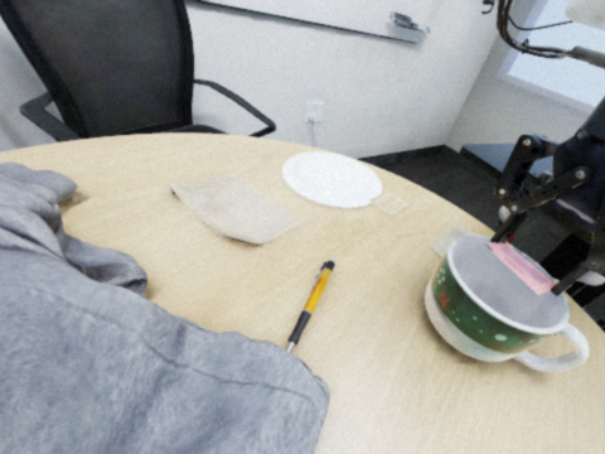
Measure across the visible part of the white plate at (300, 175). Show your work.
Actual size: about 18.5 cm
Opposite edges: (282, 167), (381, 191)
Size in the image = sqrt((381 - 282)^2 + (191 - 167)^2) = 102 px
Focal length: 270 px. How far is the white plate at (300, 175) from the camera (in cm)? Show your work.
Depth = focal length * actual size / size in the image = 270 * 18.5 / 102 = 49.0 cm
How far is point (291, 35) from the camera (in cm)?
121.6
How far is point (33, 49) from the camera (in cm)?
60.9
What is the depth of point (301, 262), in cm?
34.3
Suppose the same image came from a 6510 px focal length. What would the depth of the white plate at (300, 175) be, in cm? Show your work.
Depth = focal length * actual size / size in the image = 6510 * 18.5 / 102 = 1180.7 cm
